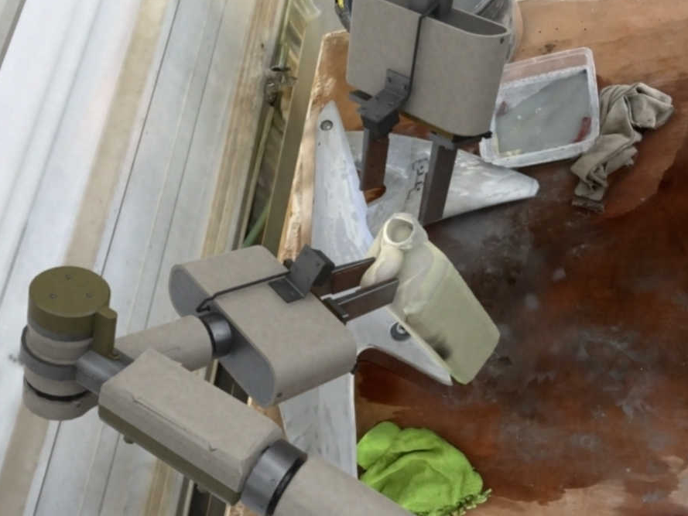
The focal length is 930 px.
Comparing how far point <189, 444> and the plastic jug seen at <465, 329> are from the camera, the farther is the plastic jug seen at <465, 329>.
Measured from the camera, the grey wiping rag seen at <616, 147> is 1.30 m away.
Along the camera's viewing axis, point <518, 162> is 1.37 m out.
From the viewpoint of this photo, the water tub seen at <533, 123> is 1.40 m away.
